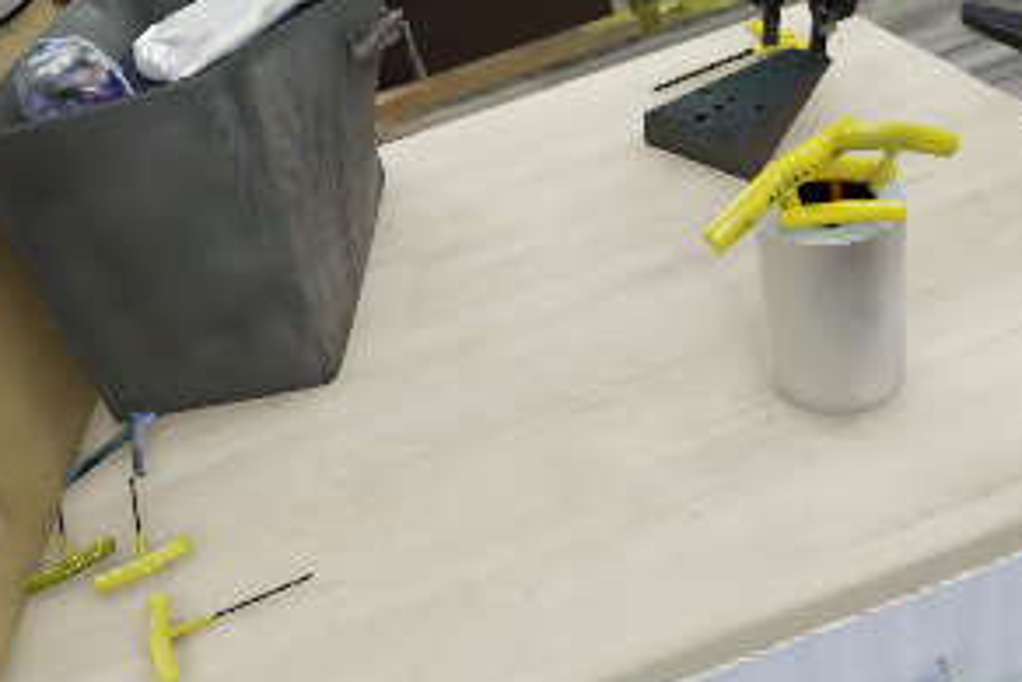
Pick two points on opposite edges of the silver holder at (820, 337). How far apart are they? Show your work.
Physical size: about 9.4 cm
Opposite edges: (763, 309), (905, 309)
Size in the image = 905 - 763 = 142 px
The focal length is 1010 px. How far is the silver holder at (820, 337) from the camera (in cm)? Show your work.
Distance from the camera = focal length * physical size / size in the image = 1010 * 9.4 / 142 = 66.9 cm
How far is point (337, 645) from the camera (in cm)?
68.5
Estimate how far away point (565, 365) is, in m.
0.859
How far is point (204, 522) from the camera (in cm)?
81.2
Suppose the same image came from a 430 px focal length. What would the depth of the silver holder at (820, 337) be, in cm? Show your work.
Distance from the camera = focal length * physical size / size in the image = 430 * 9.4 / 142 = 28.5 cm
